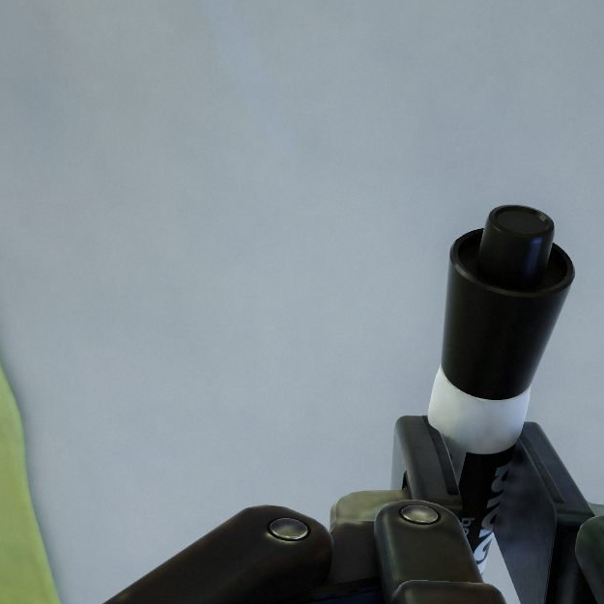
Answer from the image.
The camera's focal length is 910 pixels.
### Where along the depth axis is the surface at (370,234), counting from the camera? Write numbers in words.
two hundred eighteen millimetres

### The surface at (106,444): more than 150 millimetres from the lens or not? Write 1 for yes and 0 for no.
1

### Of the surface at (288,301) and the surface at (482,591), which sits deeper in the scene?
the surface at (288,301)

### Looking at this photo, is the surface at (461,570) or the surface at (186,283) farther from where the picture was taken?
the surface at (186,283)

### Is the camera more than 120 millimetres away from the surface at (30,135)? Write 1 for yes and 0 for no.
1

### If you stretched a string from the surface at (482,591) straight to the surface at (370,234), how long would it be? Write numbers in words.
one hundred thirty millimetres

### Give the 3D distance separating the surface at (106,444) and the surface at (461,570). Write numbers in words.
one hundred eighty-seven millimetres

